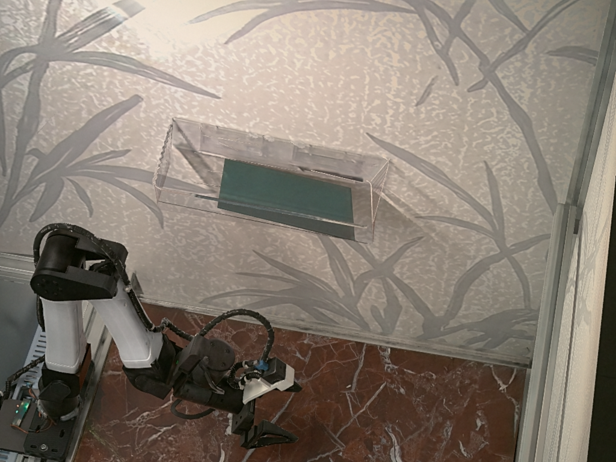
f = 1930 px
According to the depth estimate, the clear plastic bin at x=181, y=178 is 3.12 m from the camera.
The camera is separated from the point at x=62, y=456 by 3.11 m.
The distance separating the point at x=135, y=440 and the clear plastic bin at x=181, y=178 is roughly 0.44 m.
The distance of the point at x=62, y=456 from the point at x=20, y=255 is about 0.45 m.
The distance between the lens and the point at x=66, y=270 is 2.86 m.
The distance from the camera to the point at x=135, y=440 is 3.16 m.
